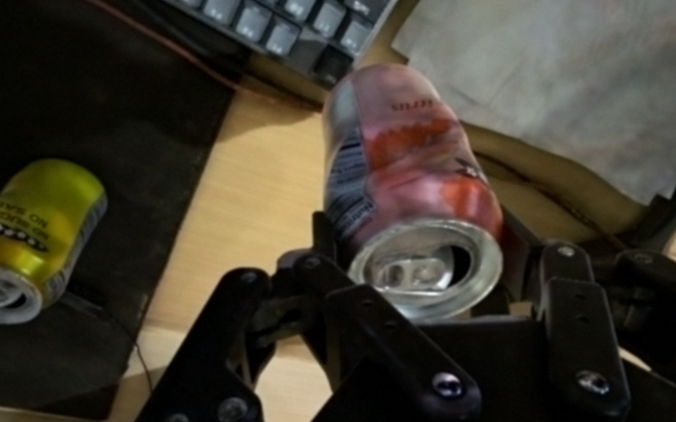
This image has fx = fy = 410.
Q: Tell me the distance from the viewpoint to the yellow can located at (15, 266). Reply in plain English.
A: 237mm, roughly.
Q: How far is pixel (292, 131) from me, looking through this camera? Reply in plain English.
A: 326mm from the camera.
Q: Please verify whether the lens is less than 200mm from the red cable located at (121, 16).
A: No
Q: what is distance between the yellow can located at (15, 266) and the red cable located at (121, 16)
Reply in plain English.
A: Around 167mm.
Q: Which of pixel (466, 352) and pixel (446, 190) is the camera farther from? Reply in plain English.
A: Pixel (446, 190) lies farther out.
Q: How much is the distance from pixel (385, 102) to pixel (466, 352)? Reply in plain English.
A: I'd say 124mm.
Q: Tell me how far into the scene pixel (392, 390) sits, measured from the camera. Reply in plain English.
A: It's 80mm away.
